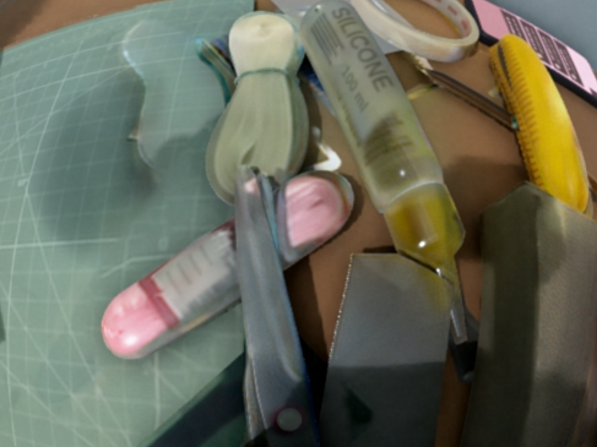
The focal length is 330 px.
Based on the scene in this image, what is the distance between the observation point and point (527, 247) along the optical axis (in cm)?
9.9

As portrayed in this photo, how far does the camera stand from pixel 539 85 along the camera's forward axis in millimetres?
131

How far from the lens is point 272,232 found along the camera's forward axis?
0.366 ft

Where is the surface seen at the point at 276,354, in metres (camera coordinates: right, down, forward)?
(-0.007, 0.042, 0.099)

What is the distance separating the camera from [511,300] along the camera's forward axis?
102 mm

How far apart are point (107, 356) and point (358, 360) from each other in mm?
94

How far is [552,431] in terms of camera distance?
0.238ft

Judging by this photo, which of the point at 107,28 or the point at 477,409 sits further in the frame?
the point at 107,28

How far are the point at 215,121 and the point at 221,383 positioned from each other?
10.9cm

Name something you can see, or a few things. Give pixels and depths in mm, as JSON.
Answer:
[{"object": "long scissors", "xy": [276, 354], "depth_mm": 99}, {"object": "translucent silicone bottle", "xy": [365, 110], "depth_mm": 125}, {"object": "thin dark stick", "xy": [500, 112], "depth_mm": 153}, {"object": "cream masking tape roll", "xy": [385, 26], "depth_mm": 165}]

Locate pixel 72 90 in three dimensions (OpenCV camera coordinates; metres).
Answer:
(-0.126, -0.079, 0.146)

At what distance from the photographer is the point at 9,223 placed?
11.7 cm

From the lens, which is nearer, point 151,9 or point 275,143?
point 275,143

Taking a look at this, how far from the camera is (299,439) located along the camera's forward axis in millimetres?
92

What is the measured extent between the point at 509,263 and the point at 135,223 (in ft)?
0.49

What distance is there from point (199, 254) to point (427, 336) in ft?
0.28

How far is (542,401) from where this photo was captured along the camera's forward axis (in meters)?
0.08

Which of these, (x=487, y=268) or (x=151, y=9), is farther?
(x=151, y=9)
